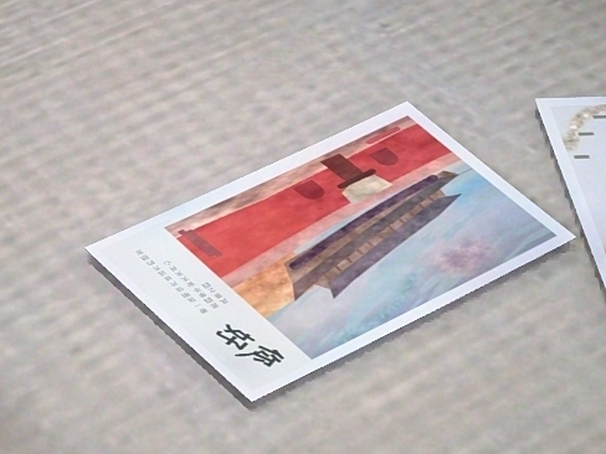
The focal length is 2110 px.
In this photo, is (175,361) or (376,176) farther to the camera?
(376,176)

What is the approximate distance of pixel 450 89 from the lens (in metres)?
0.782

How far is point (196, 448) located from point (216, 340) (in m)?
0.044

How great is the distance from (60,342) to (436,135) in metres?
0.165

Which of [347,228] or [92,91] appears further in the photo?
[92,91]

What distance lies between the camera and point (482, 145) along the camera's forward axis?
0.757m

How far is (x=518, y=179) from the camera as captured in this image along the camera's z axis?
0.744m

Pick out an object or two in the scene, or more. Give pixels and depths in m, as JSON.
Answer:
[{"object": "postcard", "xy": [415, 220], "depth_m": 0.719}]

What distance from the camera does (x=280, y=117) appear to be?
765 millimetres

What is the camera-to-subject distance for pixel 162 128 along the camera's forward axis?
2.485 feet

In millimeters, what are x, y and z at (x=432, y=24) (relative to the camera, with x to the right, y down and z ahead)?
(50, -78, 814)

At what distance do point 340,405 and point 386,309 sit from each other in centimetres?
4.4

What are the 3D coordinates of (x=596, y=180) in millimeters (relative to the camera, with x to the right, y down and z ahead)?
(102, -16, 739)

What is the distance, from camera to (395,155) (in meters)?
0.745

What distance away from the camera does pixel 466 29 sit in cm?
81.2

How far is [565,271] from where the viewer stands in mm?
708

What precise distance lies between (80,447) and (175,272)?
81 mm

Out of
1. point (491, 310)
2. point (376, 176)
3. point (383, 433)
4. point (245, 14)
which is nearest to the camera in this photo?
point (383, 433)
